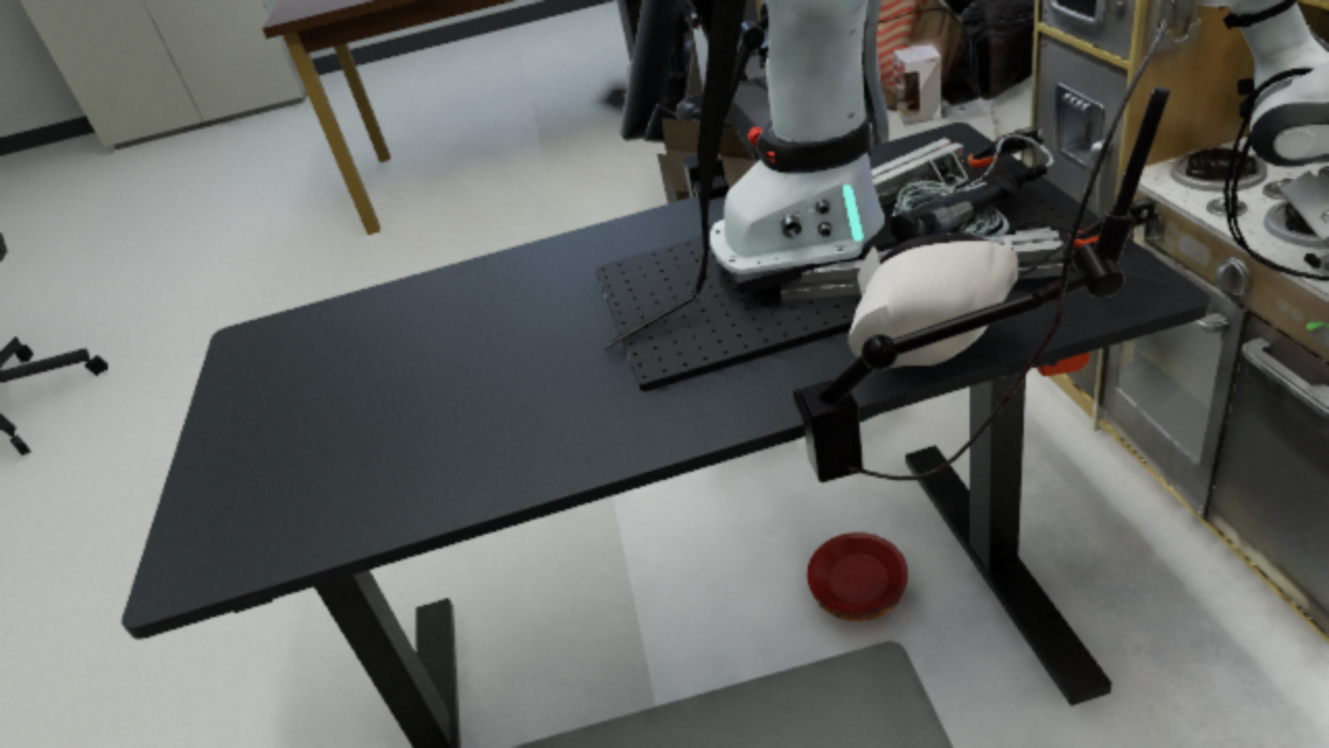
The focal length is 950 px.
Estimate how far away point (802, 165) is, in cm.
111.5
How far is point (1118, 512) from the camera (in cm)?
173.3
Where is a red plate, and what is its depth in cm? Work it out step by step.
Pixel: (848, 566)
Edge pixels: (808, 573), (907, 573)
Apparent size = 907 - 808 = 99 px
True size ≈ 17.3 cm
Distance from the camera = focal length * true size / apparent size = 950 * 17.3 / 99 = 166.0 cm
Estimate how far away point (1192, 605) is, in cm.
155.1
